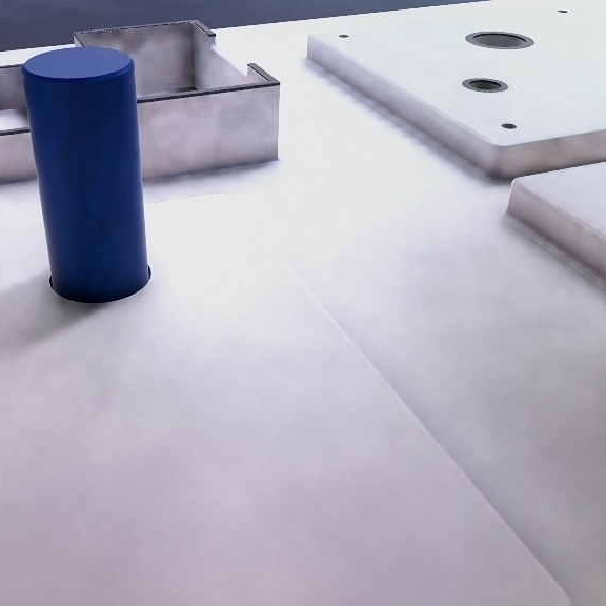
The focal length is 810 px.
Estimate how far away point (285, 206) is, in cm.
18.7
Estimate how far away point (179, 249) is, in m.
0.143
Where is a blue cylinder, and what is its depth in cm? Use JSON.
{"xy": [85, 127], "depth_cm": 11.4}
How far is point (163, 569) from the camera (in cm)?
8.6
